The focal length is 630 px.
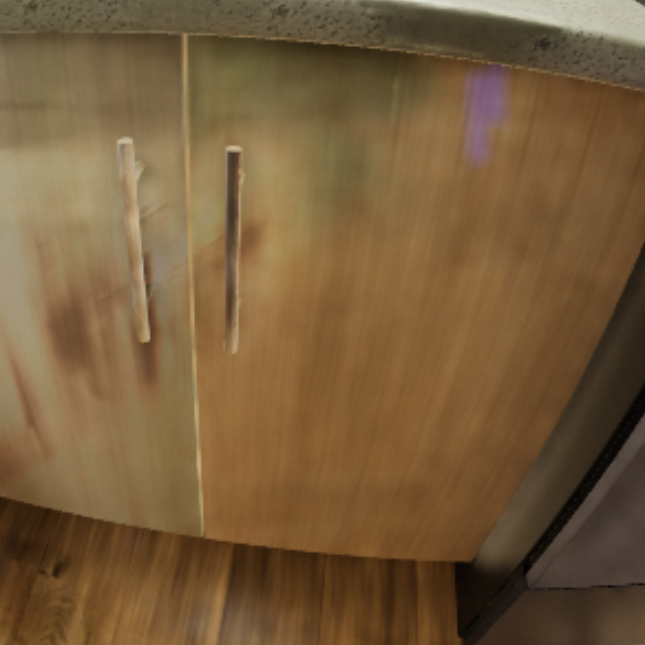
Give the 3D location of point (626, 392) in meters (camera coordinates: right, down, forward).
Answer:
(0.282, 0.069, 0.538)

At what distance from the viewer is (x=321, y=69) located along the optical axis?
16.62 inches

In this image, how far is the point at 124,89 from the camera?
0.435 meters

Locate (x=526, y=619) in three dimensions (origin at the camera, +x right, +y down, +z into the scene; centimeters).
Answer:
(28.2, 40.2, 76.1)

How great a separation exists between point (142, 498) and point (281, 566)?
0.288m

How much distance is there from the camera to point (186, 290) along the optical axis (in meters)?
0.564

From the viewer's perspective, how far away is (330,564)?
0.989 meters

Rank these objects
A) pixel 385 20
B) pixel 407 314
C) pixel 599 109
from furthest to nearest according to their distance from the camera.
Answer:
pixel 407 314, pixel 599 109, pixel 385 20

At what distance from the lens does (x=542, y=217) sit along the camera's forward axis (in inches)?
19.55

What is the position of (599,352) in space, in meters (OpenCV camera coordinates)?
(0.283, 0.035, 0.602)

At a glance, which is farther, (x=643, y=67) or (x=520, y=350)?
(x=520, y=350)

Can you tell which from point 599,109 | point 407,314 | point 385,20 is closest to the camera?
point 385,20

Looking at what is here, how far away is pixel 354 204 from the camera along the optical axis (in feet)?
1.629

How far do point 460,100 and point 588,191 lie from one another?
0.137 meters

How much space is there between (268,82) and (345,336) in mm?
254

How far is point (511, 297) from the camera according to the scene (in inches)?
21.77

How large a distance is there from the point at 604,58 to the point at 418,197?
0.599 ft

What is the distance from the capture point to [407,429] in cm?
68.1

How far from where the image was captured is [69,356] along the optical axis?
2.083ft

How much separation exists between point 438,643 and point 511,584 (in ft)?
0.751

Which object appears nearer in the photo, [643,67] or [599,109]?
[643,67]

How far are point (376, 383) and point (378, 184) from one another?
22.6 cm
